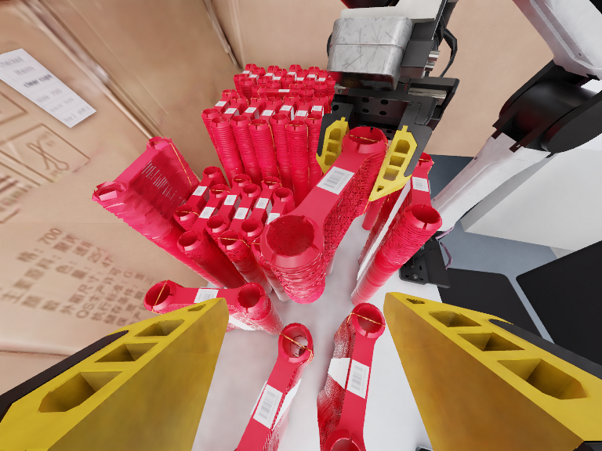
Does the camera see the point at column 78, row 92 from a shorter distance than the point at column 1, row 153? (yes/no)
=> No
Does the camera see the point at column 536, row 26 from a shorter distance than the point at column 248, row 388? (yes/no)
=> Yes
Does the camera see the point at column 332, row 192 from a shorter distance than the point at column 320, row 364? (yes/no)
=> Yes
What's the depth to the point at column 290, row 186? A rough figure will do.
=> 45 centimeters
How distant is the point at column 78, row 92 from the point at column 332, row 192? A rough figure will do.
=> 46 centimeters
